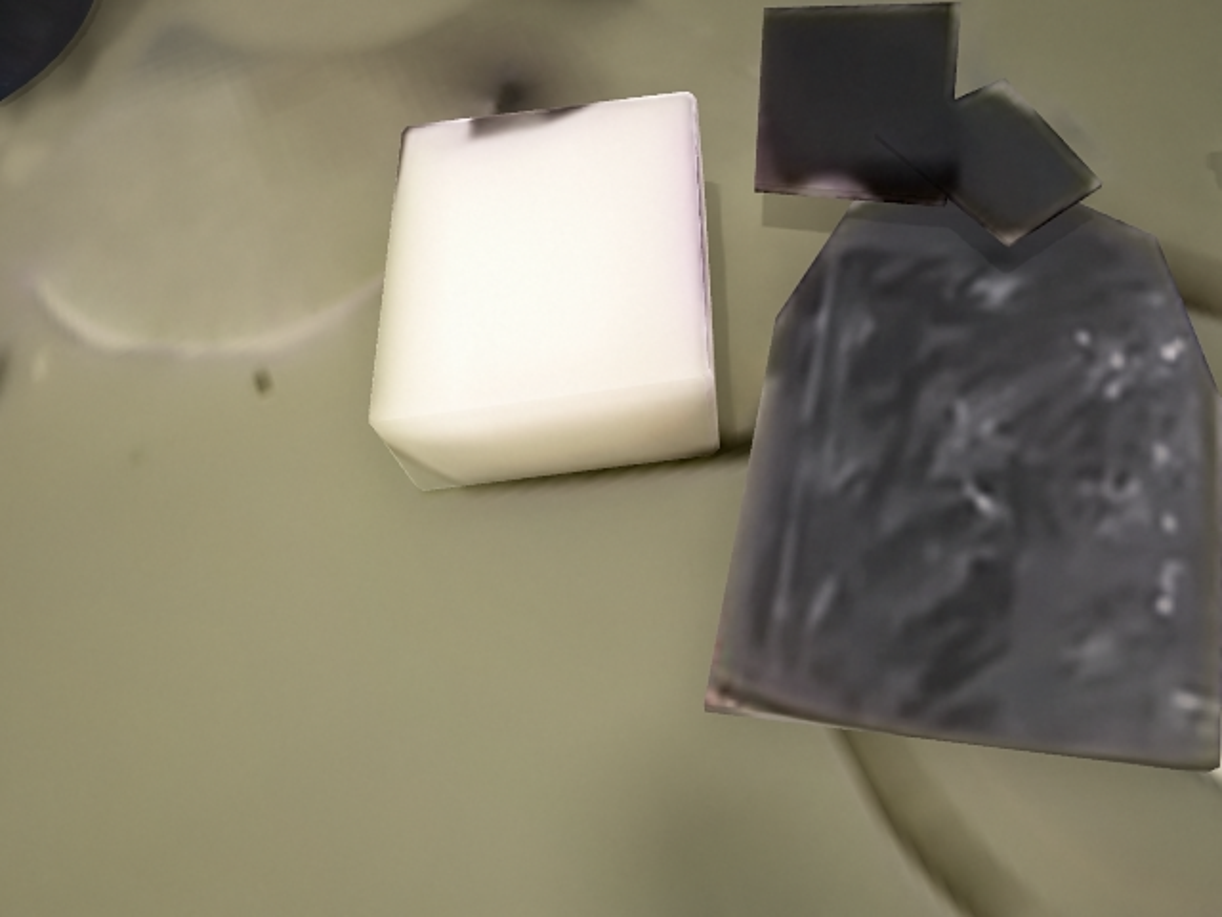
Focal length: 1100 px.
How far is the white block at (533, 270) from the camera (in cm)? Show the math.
Real size ≈ 5.7 cm
Opposite edges: (515, 112), (558, 473)
Size in pixels = sqrt((558 - 515)^2 + (473 - 112)^2) = 364 px
Distance = focal length * real size / size in pixels = 1100 * 5.7 / 364 = 17.2 cm
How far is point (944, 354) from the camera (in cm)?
16.9
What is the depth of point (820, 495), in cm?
16.1
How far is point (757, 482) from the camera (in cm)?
16.3
